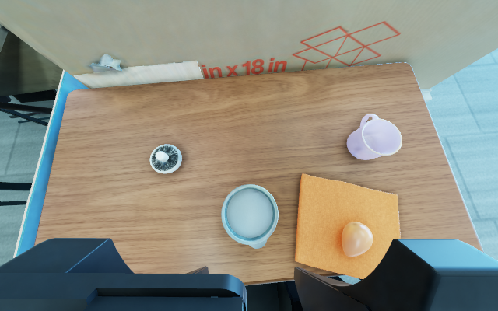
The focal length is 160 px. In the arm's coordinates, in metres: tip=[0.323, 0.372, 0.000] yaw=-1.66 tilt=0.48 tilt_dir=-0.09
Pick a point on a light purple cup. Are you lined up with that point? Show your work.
Light purple cup: at (377, 136)
Spot straight below the gripper: (251, 240)
Gap right in the image ≈ 0.197 m
Gap up in the image ≈ 0.151 m
Image right, in the arm's axes = (cos(yaw), sin(yaw)) = (cos(-1.66), sin(-1.66)) = (-0.089, -0.996)
Image up, in the arm's axes = (-sin(yaw), cos(yaw)) = (0.996, -0.089)
Move = gap right × image right + gap up × image up = 0.197 × (-0.089, -0.996) + 0.151 × (0.996, -0.089) = (0.133, -0.210) m
Target = tip + move = (0.323, 0.372) + (0.133, -0.210) = (0.456, 0.162) m
Distance to move = √(0.133² + (-0.210)²) = 0.249 m
Lined up (within 0.02 m)? 0.249 ≥ 0.02, so no
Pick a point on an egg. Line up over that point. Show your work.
Egg: at (359, 235)
Spot straight below the gripper: (251, 240)
Gap right in the image ≈ 0.131 m
Gap up in the image ≈ 0.016 m
Image right, in the arm's axes = (cos(yaw), sin(yaw)) = (cos(-1.66), sin(-1.66)) = (-0.089, -0.996)
Image up, in the arm's axes = (-sin(yaw), cos(yaw)) = (0.996, -0.089)
Move = gap right × image right + gap up × image up = 0.131 × (-0.089, -0.996) + 0.016 × (0.996, -0.089) = (0.004, -0.132) m
Target = tip + move = (0.323, 0.372) + (0.004, -0.132) = (0.327, 0.240) m
Distance to move = √(0.004² + (-0.132)²) = 0.132 m
Lined up before moving (within 0.02 m)? 0.132 ≥ 0.02, so no
